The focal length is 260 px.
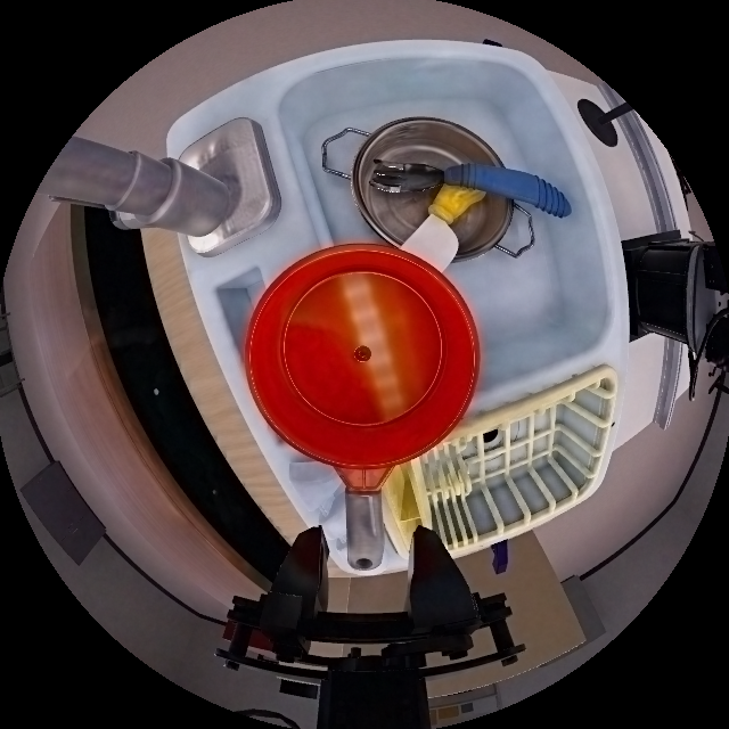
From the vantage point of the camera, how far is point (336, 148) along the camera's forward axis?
0.441ft

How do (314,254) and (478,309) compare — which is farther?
(478,309)

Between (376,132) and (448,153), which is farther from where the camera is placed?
(448,153)

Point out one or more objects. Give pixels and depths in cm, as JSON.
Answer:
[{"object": "orange pan", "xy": [355, 345], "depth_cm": 11.7}, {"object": "blue handled fork", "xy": [514, 179], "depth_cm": 10.1}, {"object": "yellow dish rack", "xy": [408, 489], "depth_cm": 17.5}]

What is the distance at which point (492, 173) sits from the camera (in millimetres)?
104

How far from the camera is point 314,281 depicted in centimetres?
10.8

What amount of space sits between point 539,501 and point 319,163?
0.33 metres

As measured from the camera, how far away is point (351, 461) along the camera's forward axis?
107mm

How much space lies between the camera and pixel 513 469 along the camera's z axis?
204 mm

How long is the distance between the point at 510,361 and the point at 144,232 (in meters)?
0.35

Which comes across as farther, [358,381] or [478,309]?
[478,309]

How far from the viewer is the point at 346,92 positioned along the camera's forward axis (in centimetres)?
9.7

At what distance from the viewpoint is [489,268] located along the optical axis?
0.520 feet

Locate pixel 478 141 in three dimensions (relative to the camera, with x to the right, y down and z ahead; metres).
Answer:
(0.072, -0.140, 0.106)

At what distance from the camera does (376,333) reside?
115 millimetres

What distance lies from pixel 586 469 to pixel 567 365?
11.8 cm

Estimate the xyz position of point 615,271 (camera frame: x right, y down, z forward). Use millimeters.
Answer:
(162, -60, 100)

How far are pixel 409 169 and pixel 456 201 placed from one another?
38 mm
